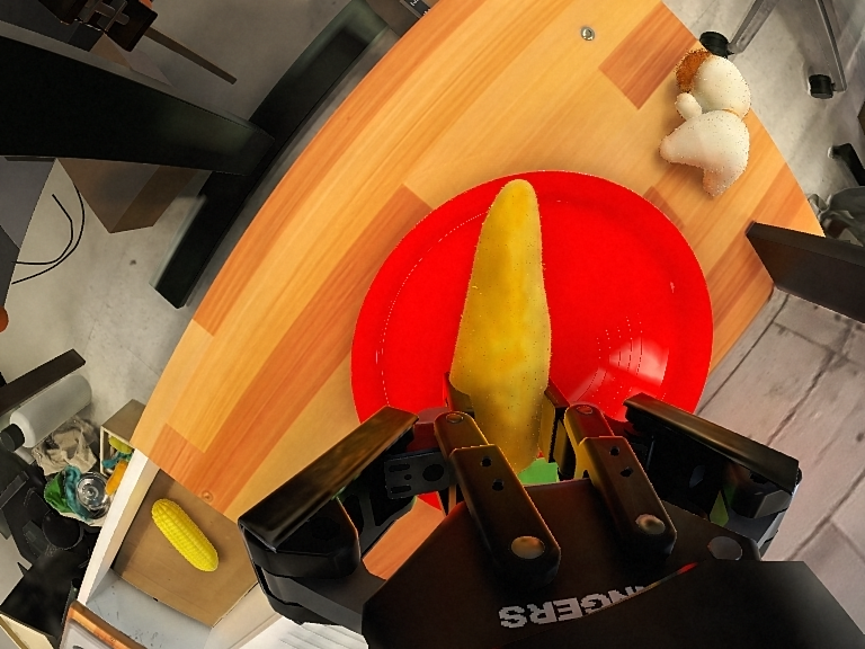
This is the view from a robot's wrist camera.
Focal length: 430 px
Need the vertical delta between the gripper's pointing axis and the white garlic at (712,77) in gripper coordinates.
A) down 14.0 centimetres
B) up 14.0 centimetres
B)
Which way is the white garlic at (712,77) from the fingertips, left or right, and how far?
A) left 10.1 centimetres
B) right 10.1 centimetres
B)
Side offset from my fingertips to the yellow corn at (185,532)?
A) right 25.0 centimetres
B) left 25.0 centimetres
B)
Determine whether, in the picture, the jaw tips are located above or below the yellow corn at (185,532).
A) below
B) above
B)
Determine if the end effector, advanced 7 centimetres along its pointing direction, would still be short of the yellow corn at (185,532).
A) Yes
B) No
A)
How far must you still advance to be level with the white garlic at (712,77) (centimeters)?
0.6 centimetres
